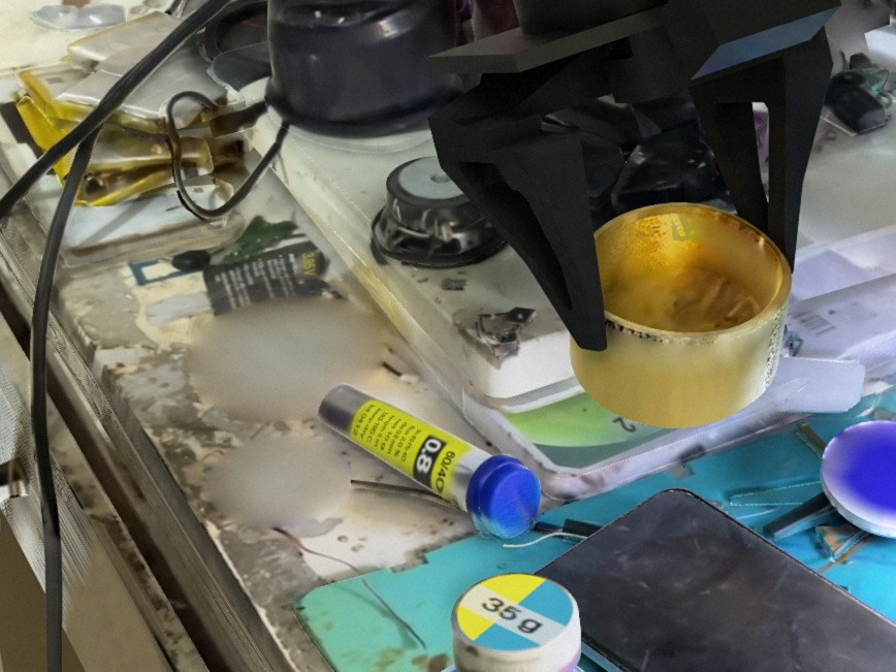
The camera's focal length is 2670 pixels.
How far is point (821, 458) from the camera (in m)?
0.95
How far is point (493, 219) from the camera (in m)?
0.85
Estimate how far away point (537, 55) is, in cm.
80.6
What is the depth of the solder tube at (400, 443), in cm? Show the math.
Real size ≈ 2.0 cm
Edge pixels: (389, 465), (415, 416)
Apparent size = √((415 - 389)² + (465 - 416)²) = 55 px
Depth = focal length × real size / apparent size = 2670 × 2.0 / 55 = 97.1 cm
